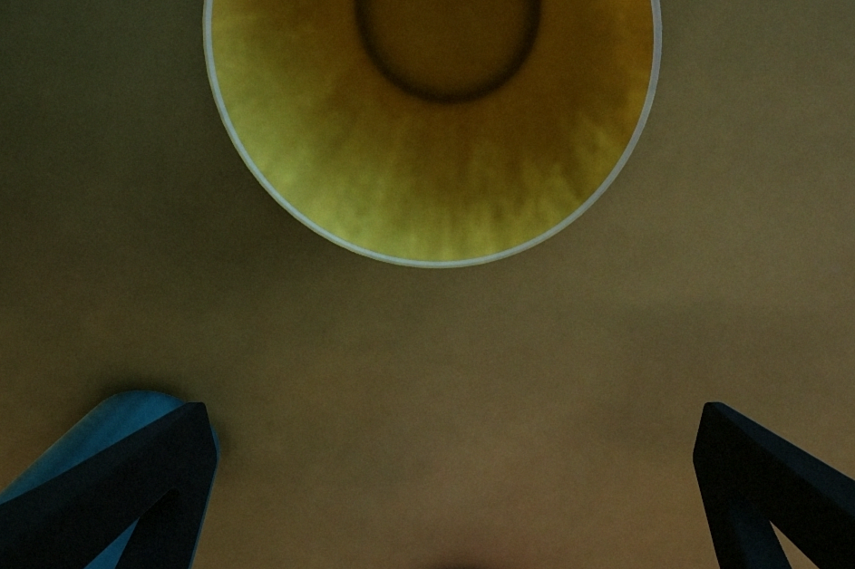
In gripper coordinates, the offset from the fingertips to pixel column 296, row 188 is 3.2 centimetres to the left, 3.4 centimetres up and 3.1 centimetres forward.
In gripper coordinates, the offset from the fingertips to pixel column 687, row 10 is 6.7 centimetres to the right, 6.0 centimetres up and 10.9 centimetres forward.
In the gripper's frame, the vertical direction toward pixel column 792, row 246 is down.
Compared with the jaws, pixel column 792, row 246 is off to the right.
